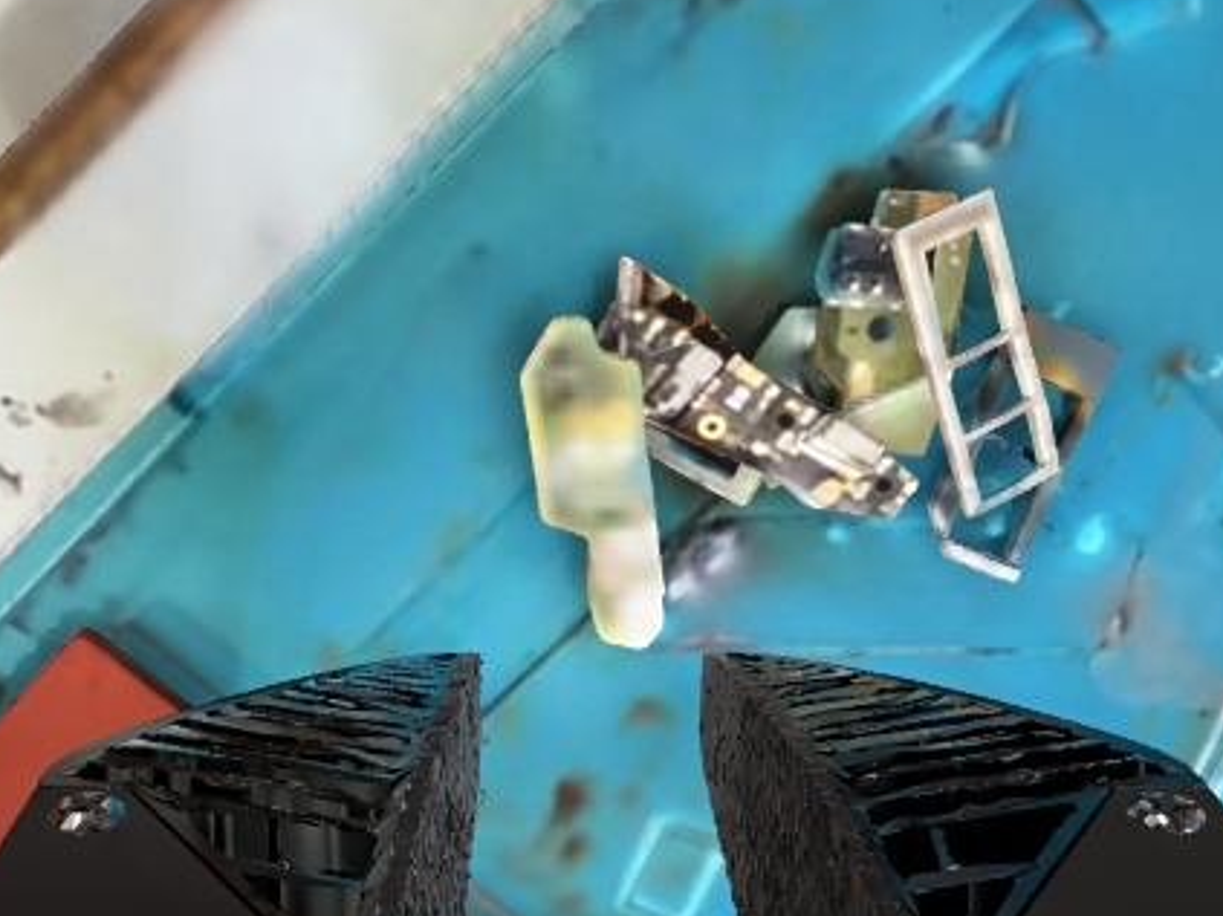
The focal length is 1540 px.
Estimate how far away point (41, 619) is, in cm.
20.3
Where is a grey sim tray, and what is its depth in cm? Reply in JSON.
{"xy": [1059, 365], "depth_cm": 19.9}
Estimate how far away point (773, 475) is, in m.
0.20
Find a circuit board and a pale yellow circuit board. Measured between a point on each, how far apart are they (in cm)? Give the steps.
Circuit board: pixel (831, 475), depth ≈ 19.4 cm
Pale yellow circuit board: pixel (585, 394), depth ≈ 19.1 cm
Difference in the image plane ≈ 3.3 cm
Depth difference = 19.4 − 19.1 = 0.3 cm
Distance = √(difference in the image plane² + depth difference²) = √(3.3² + 0.3²) = 3.3 cm
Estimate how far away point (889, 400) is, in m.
0.20
